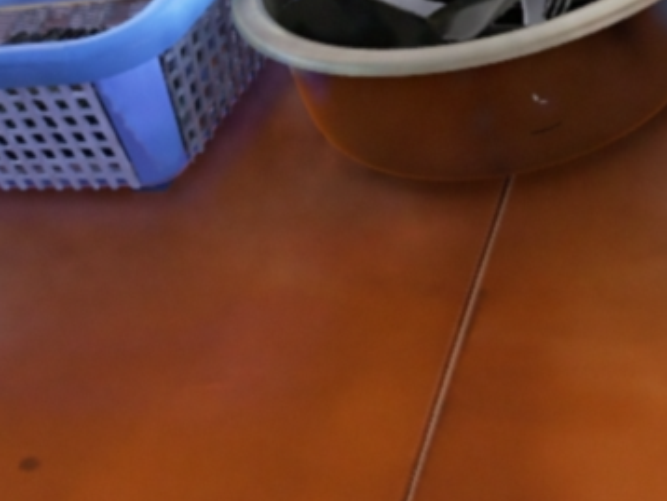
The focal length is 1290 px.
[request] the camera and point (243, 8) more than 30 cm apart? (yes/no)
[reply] Yes.
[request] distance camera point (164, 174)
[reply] Around 73.0 cm.
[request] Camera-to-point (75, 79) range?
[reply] Around 63.7 cm.
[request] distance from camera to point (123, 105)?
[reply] Around 68.4 cm.
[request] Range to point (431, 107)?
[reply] Around 63.5 cm.
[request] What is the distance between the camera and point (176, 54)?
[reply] Around 69.1 cm.
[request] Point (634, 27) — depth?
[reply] Around 62.5 cm.
